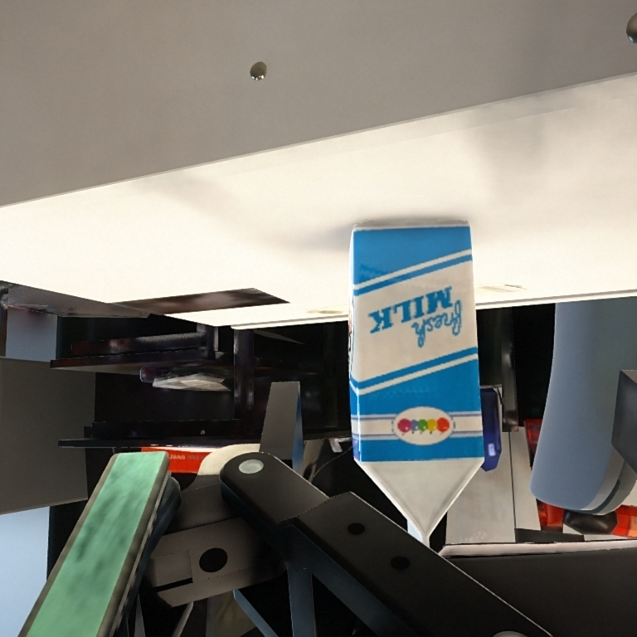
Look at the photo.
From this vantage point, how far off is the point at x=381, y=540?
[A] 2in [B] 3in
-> B
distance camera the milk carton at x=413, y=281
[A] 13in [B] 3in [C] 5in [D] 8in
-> D
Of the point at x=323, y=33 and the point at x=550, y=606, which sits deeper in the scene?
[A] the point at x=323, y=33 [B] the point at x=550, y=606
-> A
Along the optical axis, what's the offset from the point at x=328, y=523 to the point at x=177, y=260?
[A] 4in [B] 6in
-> B
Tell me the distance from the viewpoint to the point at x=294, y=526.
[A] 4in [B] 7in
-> A
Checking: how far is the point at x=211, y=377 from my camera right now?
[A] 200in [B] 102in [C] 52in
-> C
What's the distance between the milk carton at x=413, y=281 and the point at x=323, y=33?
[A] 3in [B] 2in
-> A
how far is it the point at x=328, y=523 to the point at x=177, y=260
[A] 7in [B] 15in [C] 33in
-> A
